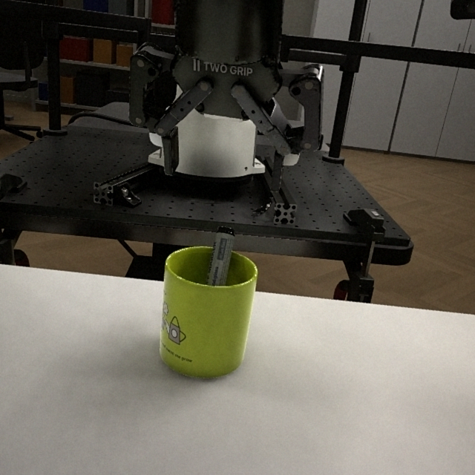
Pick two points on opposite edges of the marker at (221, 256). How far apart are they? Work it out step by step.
Real size: about 1.8 cm
Edges: (211, 255), (230, 258)
Size in pixels = sqrt((230 - 211)^2 + (258 - 255)^2) = 19 px
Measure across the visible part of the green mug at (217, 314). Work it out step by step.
Real size: about 8.2 cm
Edges: (161, 306), (250, 319)
Size in pixels = sqrt((250 - 161)^2 + (319 - 306)^2) = 90 px
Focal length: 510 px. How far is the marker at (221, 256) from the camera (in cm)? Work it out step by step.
Distance from the camera = focal length * real size / size in pixels = 510 * 1.8 / 19 = 48.3 cm
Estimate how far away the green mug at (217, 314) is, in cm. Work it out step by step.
Distance from the camera = focal length * real size / size in pixels = 510 * 8.2 / 90 = 46.5 cm
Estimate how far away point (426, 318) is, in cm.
61.6
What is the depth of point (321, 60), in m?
1.050
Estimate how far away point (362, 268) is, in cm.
70.4
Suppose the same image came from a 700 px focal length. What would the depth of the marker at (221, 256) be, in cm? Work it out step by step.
Distance from the camera = focal length * real size / size in pixels = 700 * 1.8 / 19 = 66.3 cm
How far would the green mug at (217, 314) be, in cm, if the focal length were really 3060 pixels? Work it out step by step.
Distance from the camera = focal length * real size / size in pixels = 3060 * 8.2 / 90 = 278.8 cm
